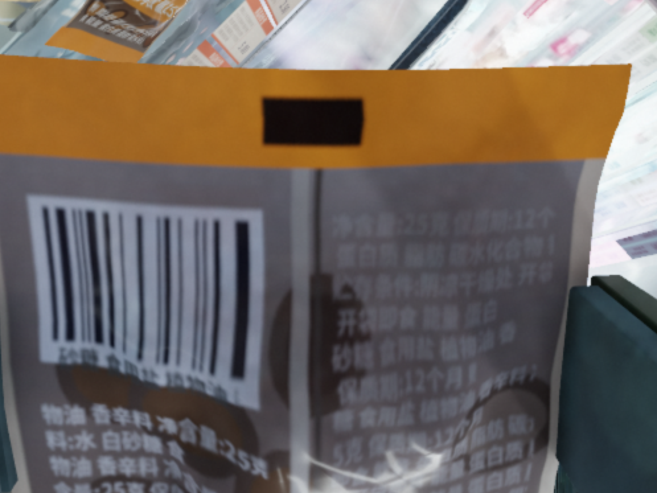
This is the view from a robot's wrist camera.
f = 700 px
Query: How far does pixel [586, 358] lie from the point of view of this shot?
Result: About 7.7 centimetres.
Query: Work out which of pixel [81, 15] and pixel [171, 94] is closer to the camera.
Result: Pixel [171, 94].
Query: How far apart, point to point, are pixel [3, 413] and pixel [529, 87]?
Result: About 7.0 centimetres.
